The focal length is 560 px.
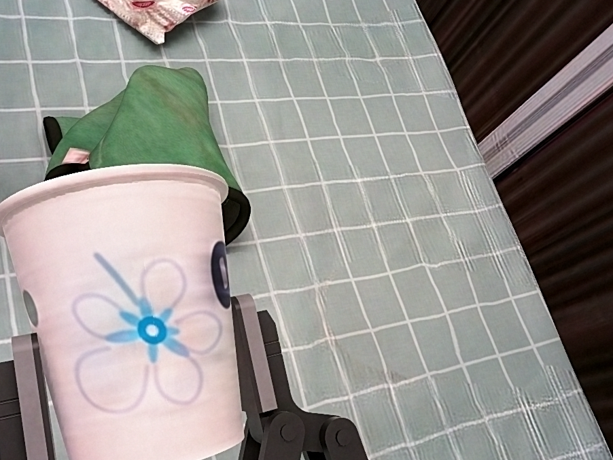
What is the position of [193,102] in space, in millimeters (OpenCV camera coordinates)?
(-88, -99, 438)

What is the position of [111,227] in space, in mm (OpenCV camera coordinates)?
(-52, -1, 147)

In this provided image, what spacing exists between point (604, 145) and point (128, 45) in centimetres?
50.9

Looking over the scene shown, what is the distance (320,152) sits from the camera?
21.37 inches

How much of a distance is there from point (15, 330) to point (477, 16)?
2.413 ft

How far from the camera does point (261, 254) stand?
1.561 ft

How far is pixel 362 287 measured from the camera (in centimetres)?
49.8

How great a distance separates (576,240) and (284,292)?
413 mm

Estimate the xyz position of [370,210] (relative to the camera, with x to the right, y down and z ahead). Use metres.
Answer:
(0.059, -0.017, 0.536)

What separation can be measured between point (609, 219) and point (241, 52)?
1.464 feet

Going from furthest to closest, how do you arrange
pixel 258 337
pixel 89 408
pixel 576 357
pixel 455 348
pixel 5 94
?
pixel 576 357, pixel 455 348, pixel 5 94, pixel 258 337, pixel 89 408

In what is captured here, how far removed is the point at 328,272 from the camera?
491mm

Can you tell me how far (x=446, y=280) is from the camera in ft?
1.745

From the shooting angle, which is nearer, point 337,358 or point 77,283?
point 77,283

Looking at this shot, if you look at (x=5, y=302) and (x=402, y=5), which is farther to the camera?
(x=402, y=5)

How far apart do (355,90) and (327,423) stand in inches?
18.40

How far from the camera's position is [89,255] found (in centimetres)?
14.5

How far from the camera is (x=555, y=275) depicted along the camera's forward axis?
732mm

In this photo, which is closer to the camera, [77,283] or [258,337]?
[77,283]

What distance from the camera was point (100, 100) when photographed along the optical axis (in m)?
0.485

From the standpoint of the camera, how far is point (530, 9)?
728 millimetres

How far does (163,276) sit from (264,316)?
4.4cm

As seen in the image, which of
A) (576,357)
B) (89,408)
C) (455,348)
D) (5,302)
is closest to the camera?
(89,408)
